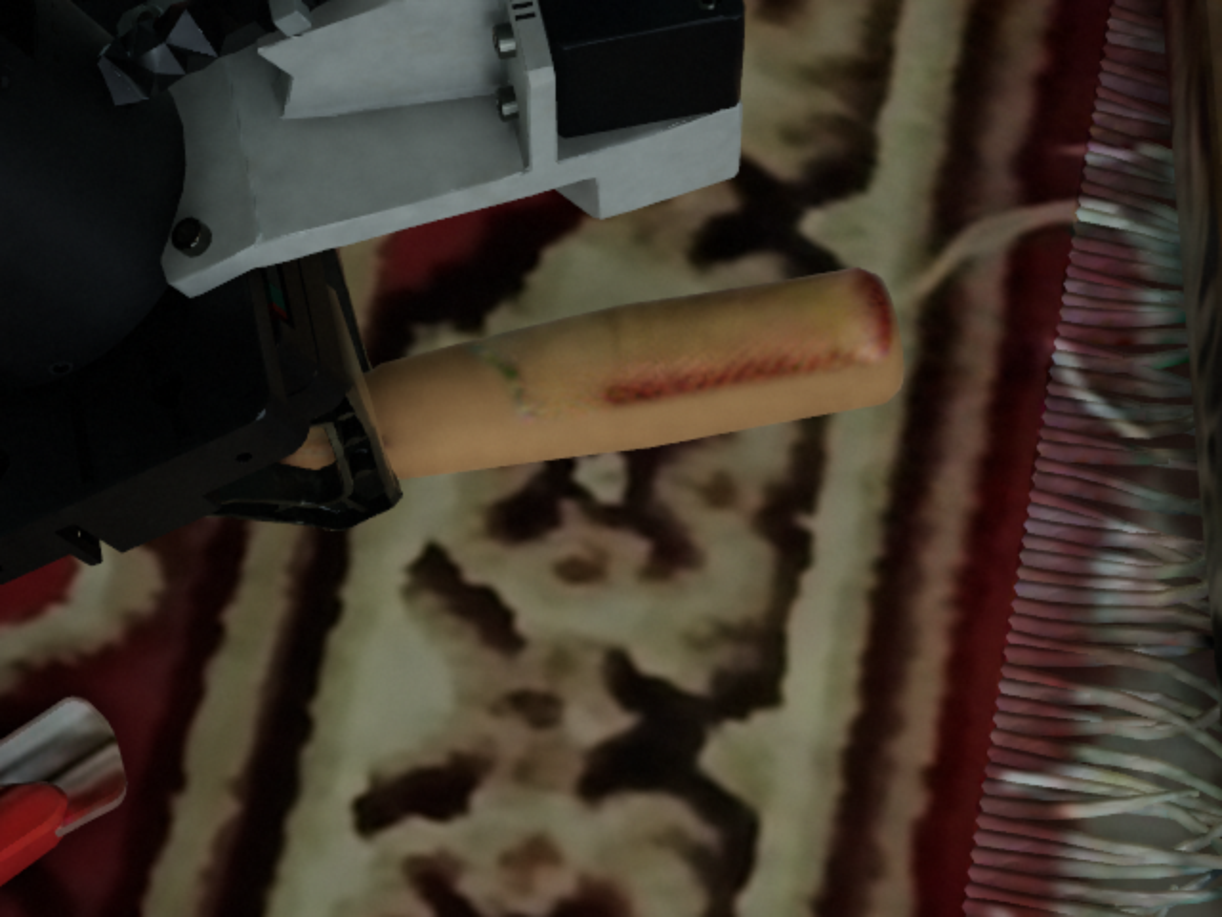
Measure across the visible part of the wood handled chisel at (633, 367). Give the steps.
True size ~ 2.6 cm
Edge pixels: (622, 303), (648, 446)
Size in the image = sqrt((648 - 622)**2 + (446 - 303)**2) = 145 px
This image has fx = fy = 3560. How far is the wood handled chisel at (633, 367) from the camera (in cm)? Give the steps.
Distance from the camera = focal length * true size / size in the image = 3560 * 2.6 / 145 = 63.8 cm
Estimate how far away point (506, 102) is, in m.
0.534
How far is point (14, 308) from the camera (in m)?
0.521
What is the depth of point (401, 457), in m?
0.621
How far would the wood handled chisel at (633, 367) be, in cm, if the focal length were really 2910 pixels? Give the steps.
Distance from the camera = focal length * true size / size in the image = 2910 * 2.6 / 145 = 52.2 cm
